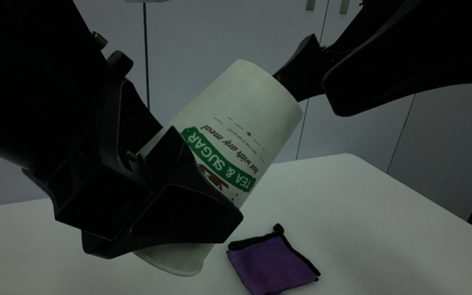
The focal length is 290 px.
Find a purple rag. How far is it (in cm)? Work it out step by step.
Position in the image: (270, 263)
Endpoints: (262, 236), (284, 291)
Span in pixels = √((284 - 262)² + (291 - 236)²) = 59 px
Actual span ≈ 9.9 cm
Depth = focal length × actual span / span in pixels = 290 × 9.9 / 59 = 48.7 cm
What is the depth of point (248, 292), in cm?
42.1
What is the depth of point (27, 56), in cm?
10.2
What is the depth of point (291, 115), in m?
0.168
